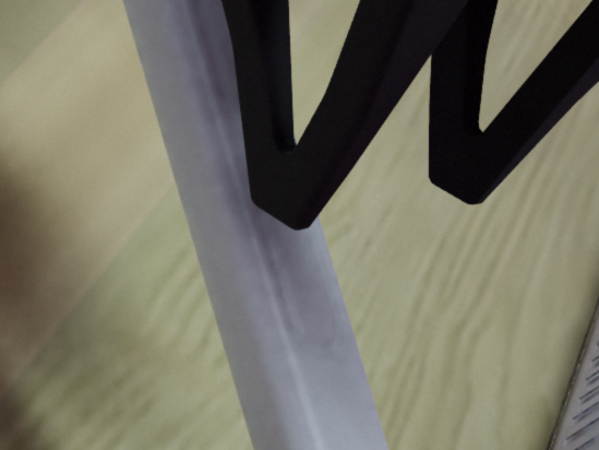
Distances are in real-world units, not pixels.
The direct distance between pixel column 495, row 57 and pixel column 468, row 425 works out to 195 mm.
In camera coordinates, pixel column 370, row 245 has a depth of 596 mm.
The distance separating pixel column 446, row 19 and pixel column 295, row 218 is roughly 55 mm.
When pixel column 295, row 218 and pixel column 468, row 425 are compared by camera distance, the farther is pixel column 468, row 425.
